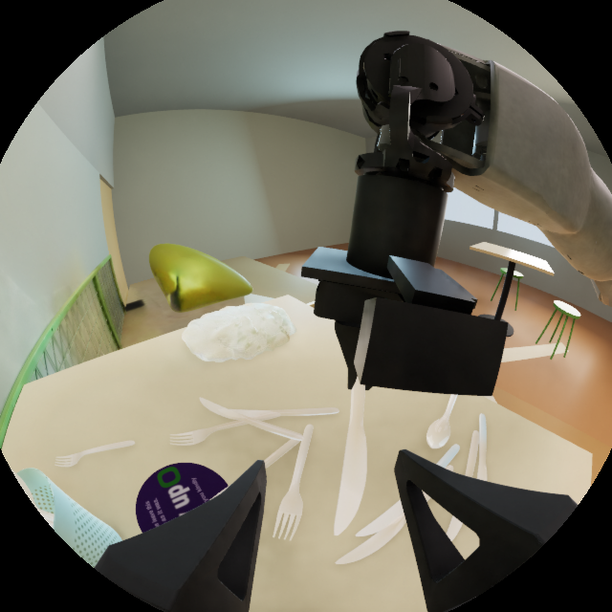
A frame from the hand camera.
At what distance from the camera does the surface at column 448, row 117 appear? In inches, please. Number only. 2.8
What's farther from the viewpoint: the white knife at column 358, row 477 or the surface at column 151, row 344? surface at column 151, row 344
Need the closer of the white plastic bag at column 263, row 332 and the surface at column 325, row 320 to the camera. white plastic bag at column 263, row 332
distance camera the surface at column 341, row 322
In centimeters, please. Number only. 12.9
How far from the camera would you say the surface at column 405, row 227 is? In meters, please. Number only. 0.105
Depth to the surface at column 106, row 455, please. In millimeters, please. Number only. 182
